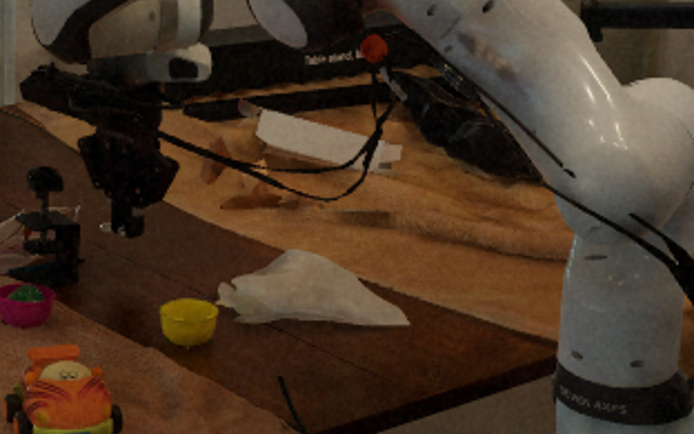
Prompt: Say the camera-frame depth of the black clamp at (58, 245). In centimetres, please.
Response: The camera is separated from the black clamp at (58, 245) by 302 centimetres.

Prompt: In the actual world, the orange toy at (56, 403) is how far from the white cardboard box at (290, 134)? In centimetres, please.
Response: Measured in 3D, the distance from the orange toy at (56, 403) to the white cardboard box at (290, 134) is 84 centimetres.

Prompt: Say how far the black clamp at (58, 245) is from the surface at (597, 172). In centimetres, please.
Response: The black clamp at (58, 245) and the surface at (597, 172) sit about 84 centimetres from each other.

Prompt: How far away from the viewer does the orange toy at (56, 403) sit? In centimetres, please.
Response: The z-distance from the camera to the orange toy at (56, 403) is 259 centimetres.

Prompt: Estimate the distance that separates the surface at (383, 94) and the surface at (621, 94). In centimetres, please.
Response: In the real scene, the surface at (383, 94) and the surface at (621, 94) are separated by 127 centimetres, point to point.

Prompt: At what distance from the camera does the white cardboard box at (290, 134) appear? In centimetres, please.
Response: The camera depth at the white cardboard box at (290, 134) is 336 centimetres.

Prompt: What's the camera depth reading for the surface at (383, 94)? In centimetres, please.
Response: The surface at (383, 94) has a depth from the camera of 366 centimetres.

